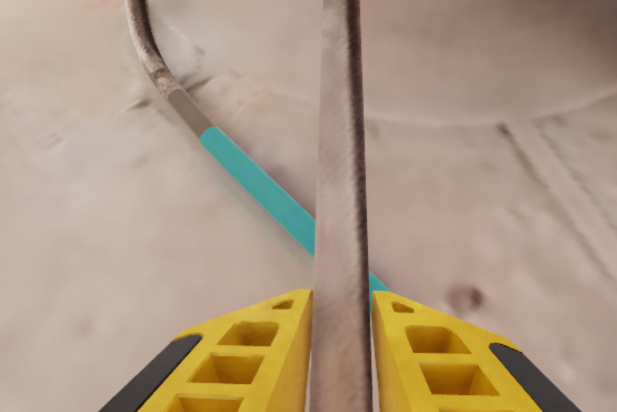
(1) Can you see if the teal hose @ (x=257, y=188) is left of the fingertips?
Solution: yes
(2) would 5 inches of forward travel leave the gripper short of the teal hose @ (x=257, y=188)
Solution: no
